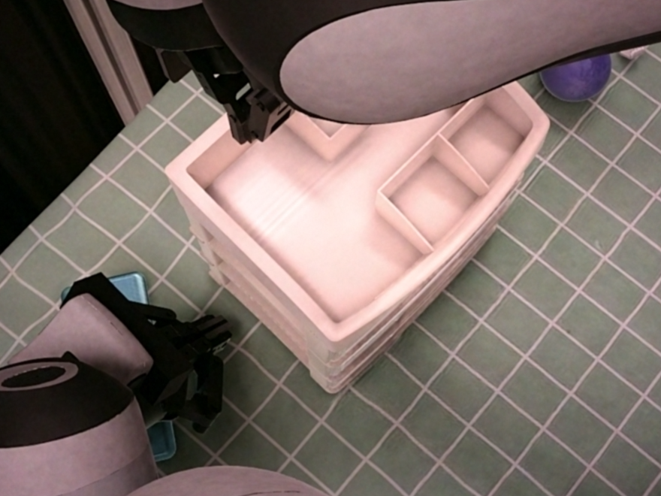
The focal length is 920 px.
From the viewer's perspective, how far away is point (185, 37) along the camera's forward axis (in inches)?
16.35

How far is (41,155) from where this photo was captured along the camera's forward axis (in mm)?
1189

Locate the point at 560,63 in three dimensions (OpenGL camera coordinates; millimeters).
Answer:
(69, 55, -272)

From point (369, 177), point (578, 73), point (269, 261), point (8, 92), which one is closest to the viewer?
point (269, 261)

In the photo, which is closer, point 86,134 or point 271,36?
point 271,36

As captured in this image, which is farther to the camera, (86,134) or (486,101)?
(86,134)

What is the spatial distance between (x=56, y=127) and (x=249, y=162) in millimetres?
673

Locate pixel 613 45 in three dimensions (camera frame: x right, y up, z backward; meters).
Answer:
(0.082, 0.059, -0.266)

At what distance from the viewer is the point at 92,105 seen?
1.350 metres

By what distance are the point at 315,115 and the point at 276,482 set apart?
4.38 inches

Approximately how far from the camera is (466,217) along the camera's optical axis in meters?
0.601

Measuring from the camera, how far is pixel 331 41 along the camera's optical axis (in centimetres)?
24.1

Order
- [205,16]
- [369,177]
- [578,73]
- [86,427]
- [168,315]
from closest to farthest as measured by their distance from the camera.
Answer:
[205,16], [86,427], [369,177], [168,315], [578,73]

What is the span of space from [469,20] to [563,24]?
0.094 feet

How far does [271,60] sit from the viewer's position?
254 millimetres

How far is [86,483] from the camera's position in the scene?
0.442 metres

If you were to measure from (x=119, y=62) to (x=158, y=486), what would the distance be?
1.168m

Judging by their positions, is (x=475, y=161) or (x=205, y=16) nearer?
(x=205, y=16)

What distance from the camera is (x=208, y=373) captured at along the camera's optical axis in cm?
69.1

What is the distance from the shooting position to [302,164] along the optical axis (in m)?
0.634

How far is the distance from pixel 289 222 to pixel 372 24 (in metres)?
0.390

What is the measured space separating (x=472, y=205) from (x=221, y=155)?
172 mm

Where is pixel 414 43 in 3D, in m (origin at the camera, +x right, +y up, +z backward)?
(0.022, 0.054, -0.241)
